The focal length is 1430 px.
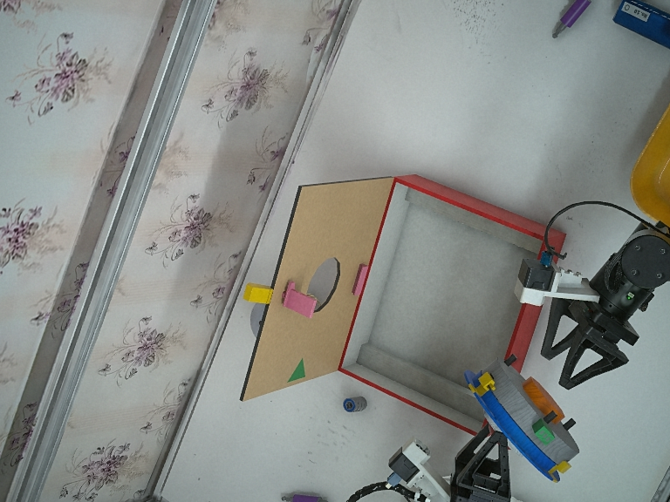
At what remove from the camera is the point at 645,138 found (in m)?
1.893

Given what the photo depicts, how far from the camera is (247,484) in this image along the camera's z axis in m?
2.271

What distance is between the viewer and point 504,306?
6.605 ft

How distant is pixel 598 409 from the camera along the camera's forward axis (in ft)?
6.440

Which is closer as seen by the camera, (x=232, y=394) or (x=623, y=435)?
(x=623, y=435)

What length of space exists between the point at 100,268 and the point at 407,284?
461 mm

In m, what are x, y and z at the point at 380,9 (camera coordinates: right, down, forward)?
(0.066, -0.350, 2.070)

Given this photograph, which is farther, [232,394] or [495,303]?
[232,394]

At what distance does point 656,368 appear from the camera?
191.6cm

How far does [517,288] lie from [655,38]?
0.417m

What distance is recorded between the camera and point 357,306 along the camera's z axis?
6.755ft

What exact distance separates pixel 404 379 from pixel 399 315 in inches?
3.73

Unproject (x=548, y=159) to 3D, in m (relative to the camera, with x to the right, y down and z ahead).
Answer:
(0.293, -0.125, 1.964)

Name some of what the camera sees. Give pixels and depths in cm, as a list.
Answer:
- blue disc (539, 457): 169.9 cm
- housing (514, 394): 169.6 cm
- purple cylinder (572, 14): 190.7 cm

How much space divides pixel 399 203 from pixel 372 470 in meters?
0.414

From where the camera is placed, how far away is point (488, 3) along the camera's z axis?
1986 millimetres

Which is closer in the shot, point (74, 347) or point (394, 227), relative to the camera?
point (74, 347)

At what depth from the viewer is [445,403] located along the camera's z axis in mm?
2052
